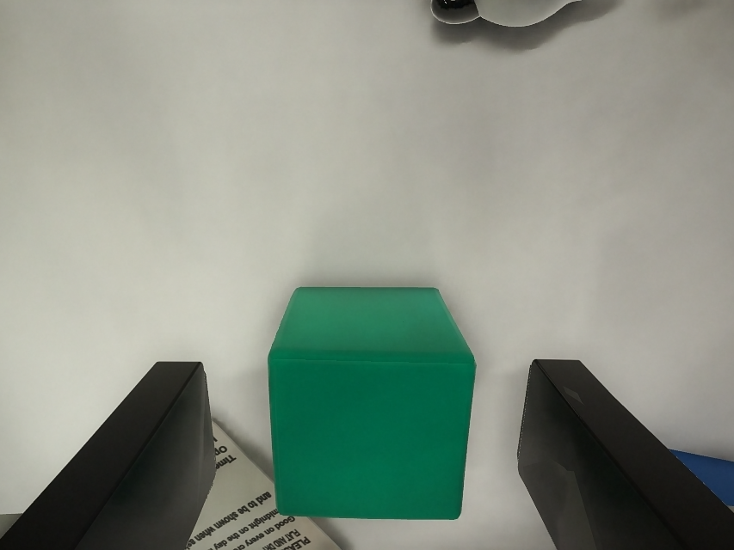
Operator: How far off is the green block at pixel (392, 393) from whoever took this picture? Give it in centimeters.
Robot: 6.2 centimeters.
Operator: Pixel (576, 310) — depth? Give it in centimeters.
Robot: 9.2 centimeters.
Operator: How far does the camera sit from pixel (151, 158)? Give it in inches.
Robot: 3.1 inches.
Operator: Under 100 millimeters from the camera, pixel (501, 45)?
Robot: Yes.
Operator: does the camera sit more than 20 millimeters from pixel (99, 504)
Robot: Yes.
